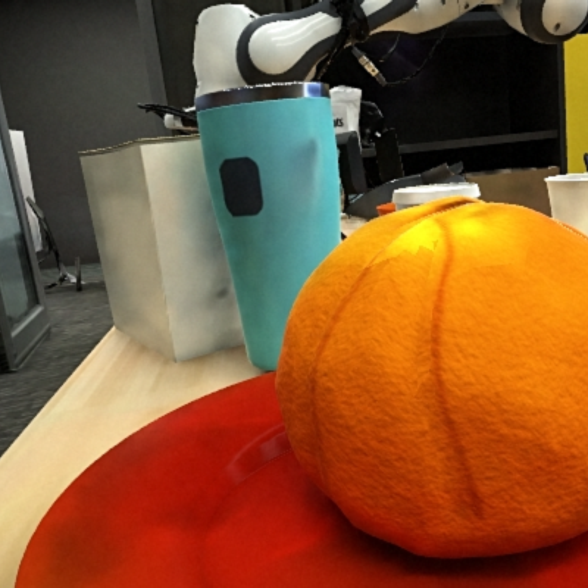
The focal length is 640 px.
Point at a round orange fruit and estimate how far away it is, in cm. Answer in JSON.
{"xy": [438, 322], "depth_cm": 18.9}
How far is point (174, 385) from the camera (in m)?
0.414
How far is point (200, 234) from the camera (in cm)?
45.7
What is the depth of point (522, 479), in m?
0.186
